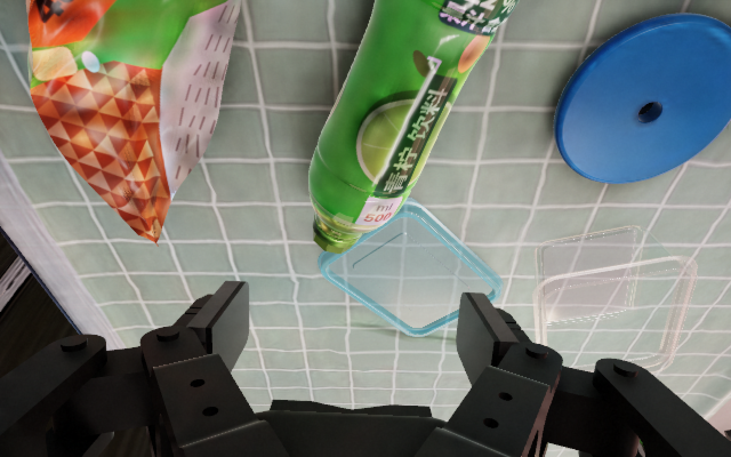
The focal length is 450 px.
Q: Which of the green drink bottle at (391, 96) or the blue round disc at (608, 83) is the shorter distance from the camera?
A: The nearer one is the green drink bottle.
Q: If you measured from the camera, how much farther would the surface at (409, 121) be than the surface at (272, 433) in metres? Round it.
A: 0.16 m.
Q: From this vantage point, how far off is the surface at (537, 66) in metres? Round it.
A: I'd estimate 0.27 m.
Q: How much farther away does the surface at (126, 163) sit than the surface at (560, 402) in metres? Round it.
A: Around 0.13 m, I think.
